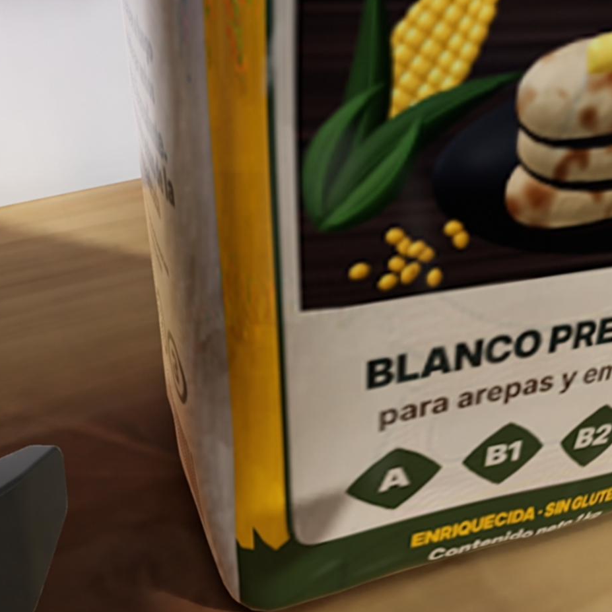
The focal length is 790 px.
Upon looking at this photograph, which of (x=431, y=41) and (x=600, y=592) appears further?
(x=600, y=592)

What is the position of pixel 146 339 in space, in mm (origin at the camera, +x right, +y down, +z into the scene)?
(-46, 10, 229)

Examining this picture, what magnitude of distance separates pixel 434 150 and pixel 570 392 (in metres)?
0.059

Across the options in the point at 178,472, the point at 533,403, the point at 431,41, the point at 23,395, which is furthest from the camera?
the point at 23,395

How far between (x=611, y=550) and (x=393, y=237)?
99 mm

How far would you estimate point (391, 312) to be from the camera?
11.5 cm

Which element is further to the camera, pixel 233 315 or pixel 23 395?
pixel 23 395

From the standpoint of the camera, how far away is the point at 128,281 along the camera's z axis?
25.5 centimetres

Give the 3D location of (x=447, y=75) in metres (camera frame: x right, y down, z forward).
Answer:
(0.017, -0.028, 0.097)

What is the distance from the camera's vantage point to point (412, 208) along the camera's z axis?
10.7 centimetres

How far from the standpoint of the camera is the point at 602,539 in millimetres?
169

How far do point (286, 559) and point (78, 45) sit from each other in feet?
0.699

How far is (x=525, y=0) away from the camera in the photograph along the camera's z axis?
0.094m

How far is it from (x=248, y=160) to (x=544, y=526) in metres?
0.106

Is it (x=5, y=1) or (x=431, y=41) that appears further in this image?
(x=5, y=1)

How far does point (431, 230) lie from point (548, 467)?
2.61 inches

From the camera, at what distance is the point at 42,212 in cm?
29.5

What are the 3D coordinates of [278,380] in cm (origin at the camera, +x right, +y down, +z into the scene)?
(-0.4, 1.1, 11.9)

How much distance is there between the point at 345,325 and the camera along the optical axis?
115mm

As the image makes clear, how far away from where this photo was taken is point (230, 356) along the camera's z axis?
0.119 m

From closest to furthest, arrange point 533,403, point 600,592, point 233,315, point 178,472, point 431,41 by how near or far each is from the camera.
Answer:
point 431,41 < point 233,315 < point 533,403 < point 600,592 < point 178,472

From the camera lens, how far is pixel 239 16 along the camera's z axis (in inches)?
3.56

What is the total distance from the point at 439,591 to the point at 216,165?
0.333ft
